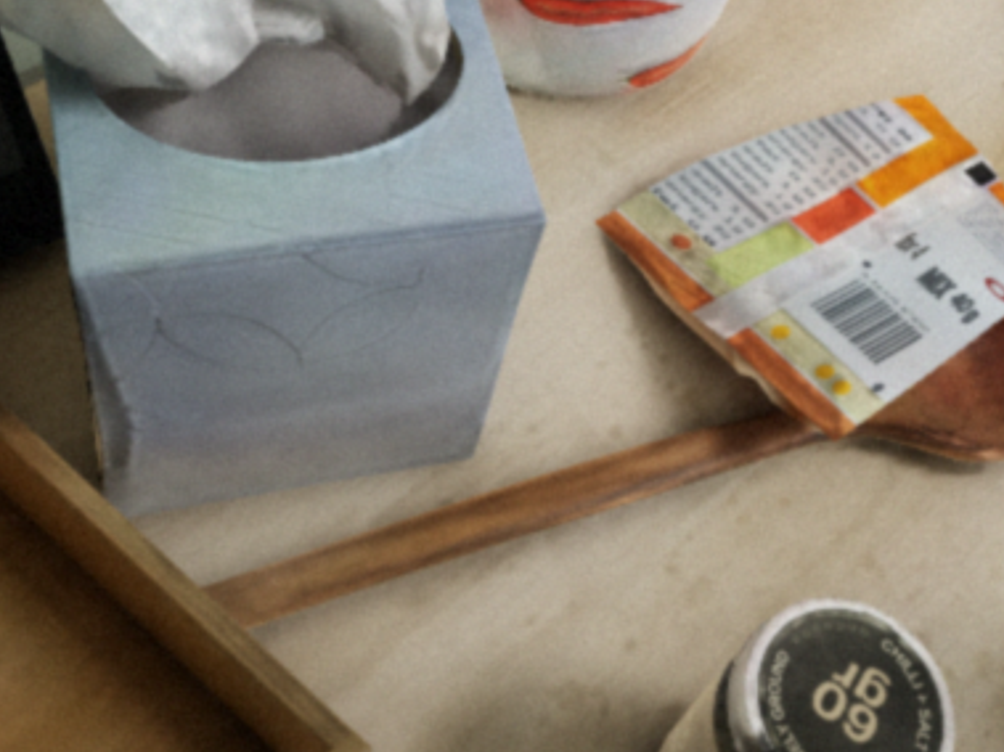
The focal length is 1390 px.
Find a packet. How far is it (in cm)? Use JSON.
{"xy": [883, 223], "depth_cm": 48.8}
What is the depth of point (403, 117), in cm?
36.5
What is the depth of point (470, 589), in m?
0.416
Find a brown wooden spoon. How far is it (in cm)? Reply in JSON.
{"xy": [586, 477], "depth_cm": 43.1}
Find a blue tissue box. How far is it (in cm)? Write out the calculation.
Location: (218, 231)
Opposite edges: (66, 249), (531, 169)
Apparent span = √((531 − 66)² + (249 − 169)²) = 472 px
Actual span ≈ 10.9 cm
Depth = focal length × actual span ÷ apparent span = 1390 × 10.9 ÷ 472 = 32.1 cm
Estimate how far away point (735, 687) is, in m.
0.332
